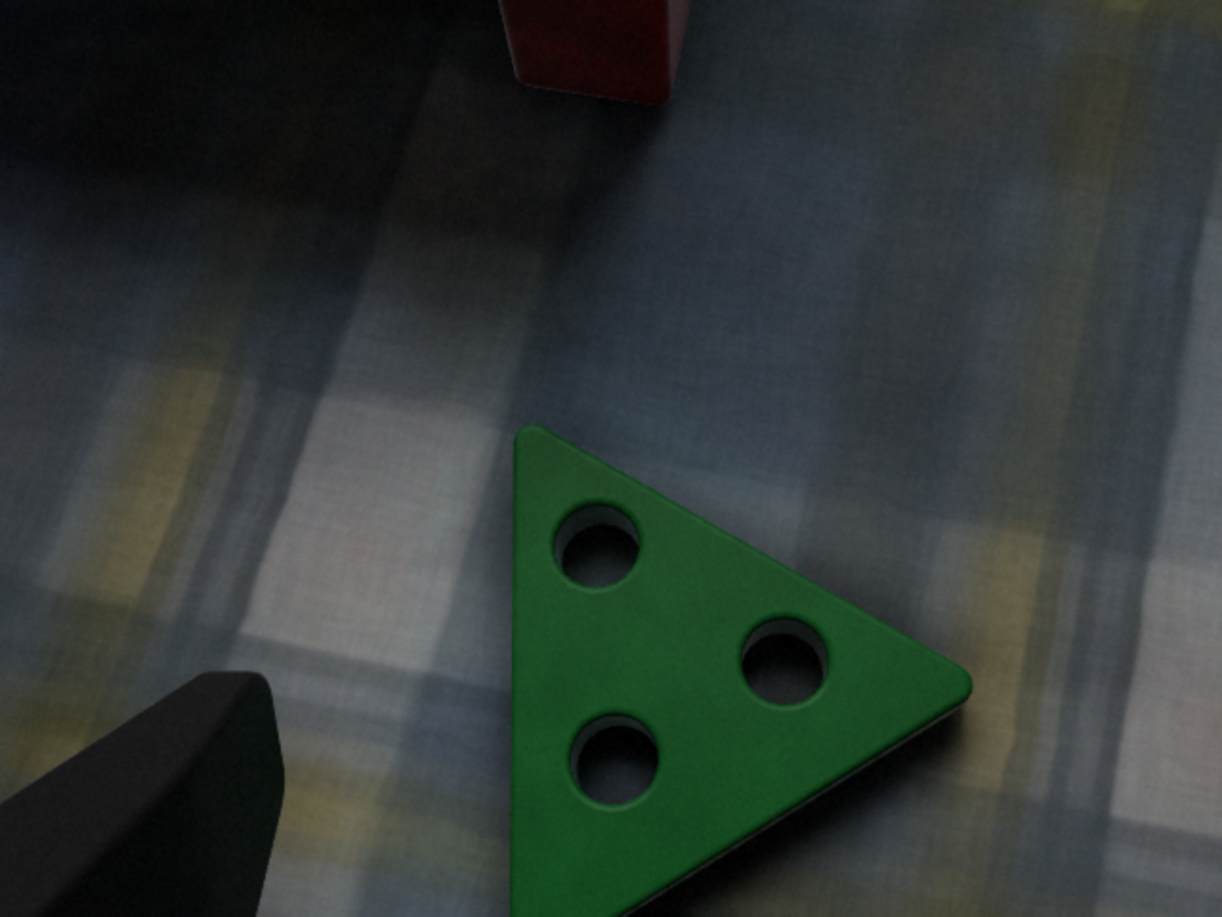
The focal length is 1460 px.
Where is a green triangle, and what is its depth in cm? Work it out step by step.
Pixel: (652, 675)
Edge pixels: (512, 670), (967, 674)
Span in the image = sqrt((967 - 512)^2 + (674 - 670)^2) = 455 px
Real span: about 4.4 cm
Distance from the camera = focal length * real span / span in the image = 1460 * 4.4 / 455 = 14.1 cm
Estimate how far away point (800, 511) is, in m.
0.155
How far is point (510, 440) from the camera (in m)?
0.158
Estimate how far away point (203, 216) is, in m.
0.165
